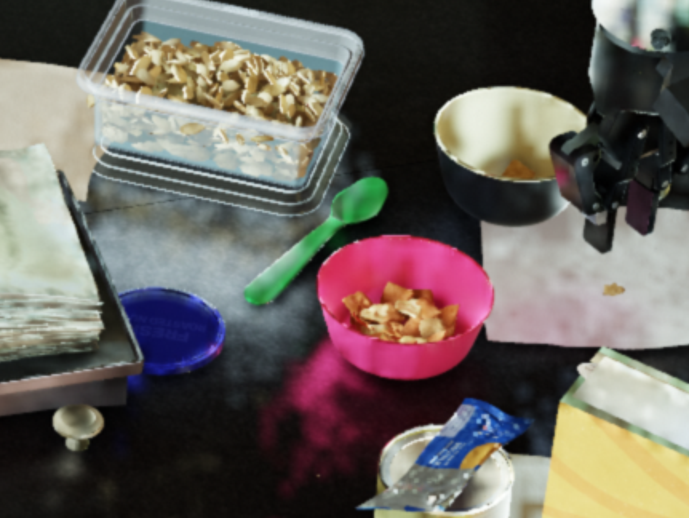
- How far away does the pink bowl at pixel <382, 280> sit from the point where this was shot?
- 2.45 m
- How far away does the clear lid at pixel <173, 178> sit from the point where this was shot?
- 2.53 m
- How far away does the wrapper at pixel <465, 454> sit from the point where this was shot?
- 2.21 m
